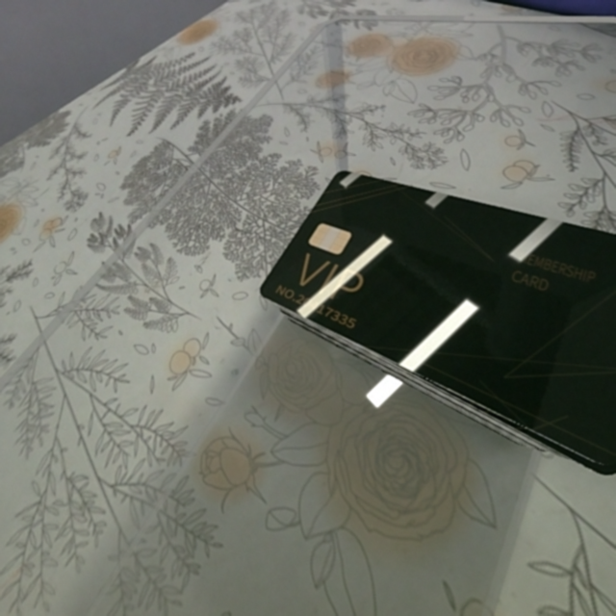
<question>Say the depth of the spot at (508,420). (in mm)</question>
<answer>53</answer>
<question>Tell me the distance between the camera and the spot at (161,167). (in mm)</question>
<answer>162</answer>
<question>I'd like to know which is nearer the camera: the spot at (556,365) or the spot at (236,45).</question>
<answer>spot at (556,365)</answer>
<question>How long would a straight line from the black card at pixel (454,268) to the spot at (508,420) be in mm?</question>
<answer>37</answer>
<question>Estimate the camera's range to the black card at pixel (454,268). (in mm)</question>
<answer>66</answer>
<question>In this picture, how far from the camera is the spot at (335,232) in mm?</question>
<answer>78</answer>
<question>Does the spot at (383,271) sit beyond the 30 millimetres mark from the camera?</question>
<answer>yes</answer>
